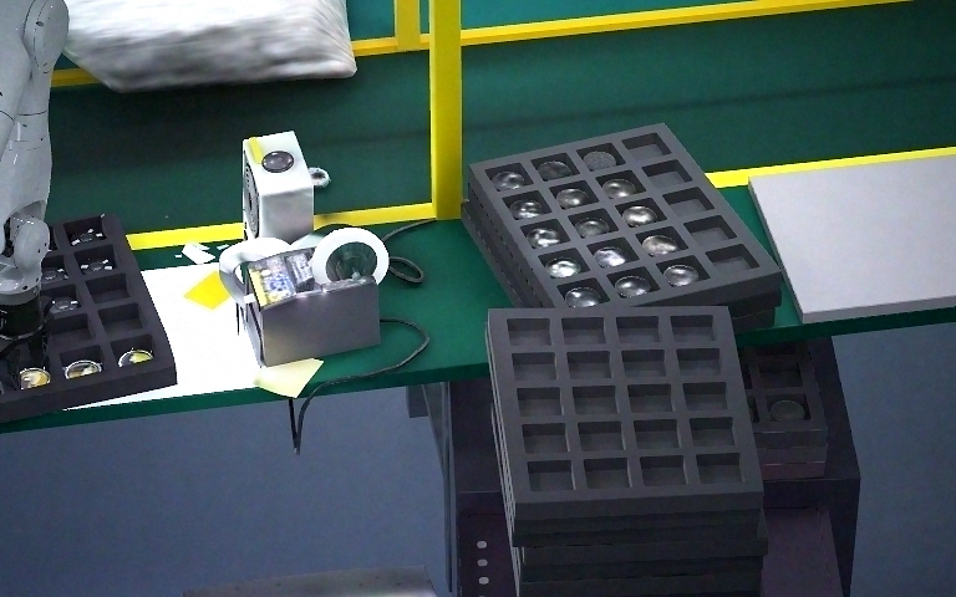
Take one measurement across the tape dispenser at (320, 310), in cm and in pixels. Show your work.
Physical size ≈ 16.1 cm
Edge pixels: (307, 247), (330, 354)
Size in pixels = √((330 - 307)² + (354 - 247)²) = 109 px
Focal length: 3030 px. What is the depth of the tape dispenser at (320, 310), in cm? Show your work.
Depth = focal length × physical size / size in pixels = 3030 × 16.1 / 109 = 447.6 cm
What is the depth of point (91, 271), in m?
4.601
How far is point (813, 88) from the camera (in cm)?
501.5
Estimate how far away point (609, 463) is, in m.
4.085
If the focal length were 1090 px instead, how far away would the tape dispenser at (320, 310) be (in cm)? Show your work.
Depth = focal length × physical size / size in pixels = 1090 × 16.1 / 109 = 161.0 cm
